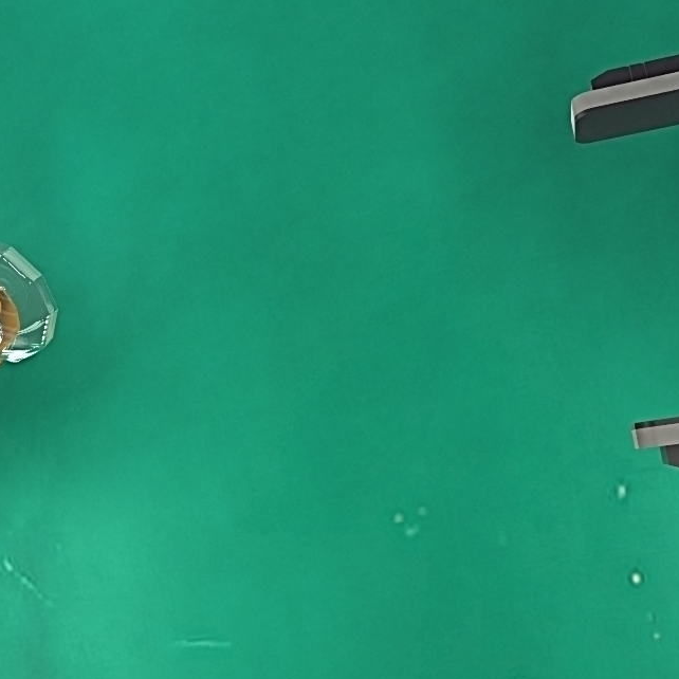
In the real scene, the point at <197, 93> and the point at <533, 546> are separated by 14.9 in, point to point.
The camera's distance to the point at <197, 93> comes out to 21.6 in.
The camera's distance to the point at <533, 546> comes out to 17.3 in.
